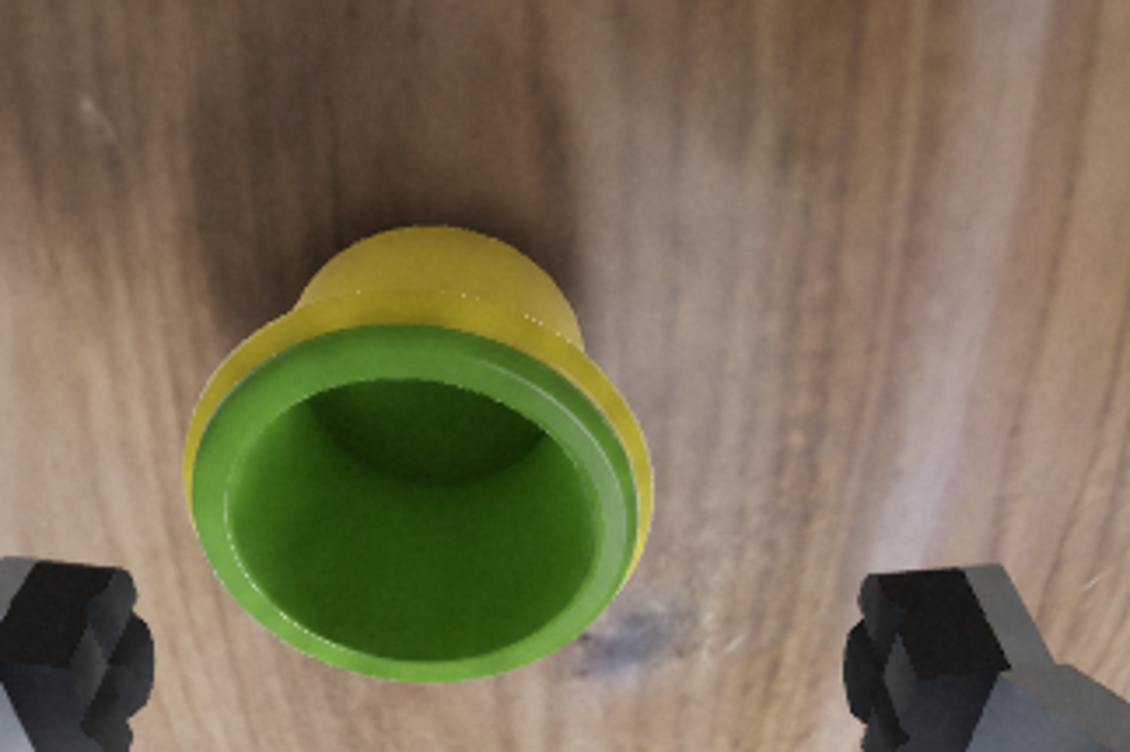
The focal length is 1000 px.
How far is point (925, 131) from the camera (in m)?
0.129
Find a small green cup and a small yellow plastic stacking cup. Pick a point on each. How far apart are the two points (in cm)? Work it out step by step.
Small green cup: at (316, 484), depth ≈ 13.4 cm
Small yellow plastic stacking cup: at (400, 281), depth ≈ 11.5 cm
Gap in the image plane ≈ 3.1 cm
Depth gap = 13.4 − 11.5 = 1.9 cm
Straight-line distance = √(gap in the image plane² + depth gap²) = √(3.1² + 1.9²) = 3.6 cm
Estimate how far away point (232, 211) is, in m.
0.133
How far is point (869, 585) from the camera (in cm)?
9.5
